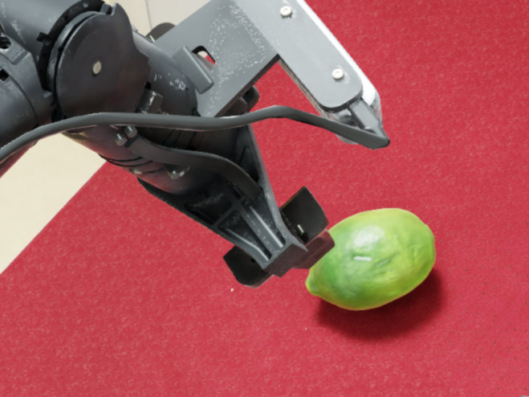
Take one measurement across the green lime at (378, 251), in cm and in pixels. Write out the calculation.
Actual size ≈ 7.1 cm
Opposite edges: (351, 310), (399, 209)
Size in pixels = sqrt((399 - 351)^2 + (310 - 209)^2) = 112 px
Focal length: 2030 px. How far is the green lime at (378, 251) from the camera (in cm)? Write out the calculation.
Distance from the camera = focal length * actual size / size in pixels = 2030 * 7.1 / 112 = 128.7 cm
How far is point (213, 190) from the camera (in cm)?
99.2
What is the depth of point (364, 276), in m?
1.275
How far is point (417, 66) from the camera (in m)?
1.425
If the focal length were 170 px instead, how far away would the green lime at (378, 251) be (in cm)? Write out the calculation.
Distance from the camera = focal length * actual size / size in pixels = 170 * 7.1 / 112 = 10.8 cm
